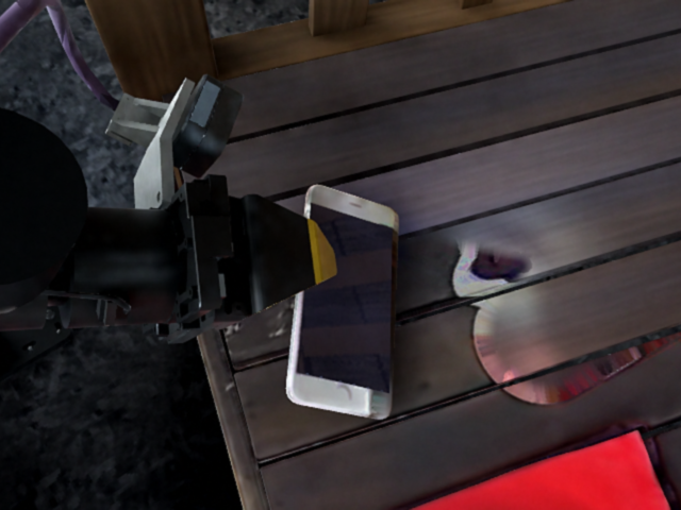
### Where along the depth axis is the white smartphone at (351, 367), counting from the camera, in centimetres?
Roughly 32.8 cm

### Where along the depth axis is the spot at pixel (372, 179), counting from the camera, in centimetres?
Roughly 40.6 cm

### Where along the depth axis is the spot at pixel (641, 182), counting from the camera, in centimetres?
Roughly 41.9 cm

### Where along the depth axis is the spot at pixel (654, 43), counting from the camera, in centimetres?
Roughly 46.8 cm

